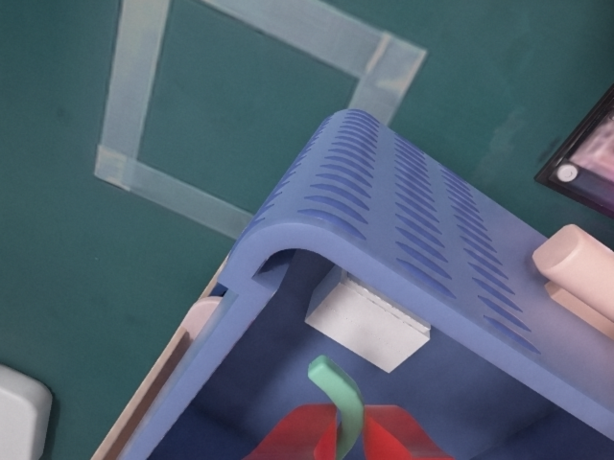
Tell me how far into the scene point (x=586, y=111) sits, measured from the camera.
approximately 157 millimeters
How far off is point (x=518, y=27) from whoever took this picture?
approximately 148 millimeters
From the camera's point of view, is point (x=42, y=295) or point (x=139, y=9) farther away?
point (x=42, y=295)
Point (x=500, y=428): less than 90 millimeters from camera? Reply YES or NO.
NO
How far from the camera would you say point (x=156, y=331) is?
approximately 266 millimeters
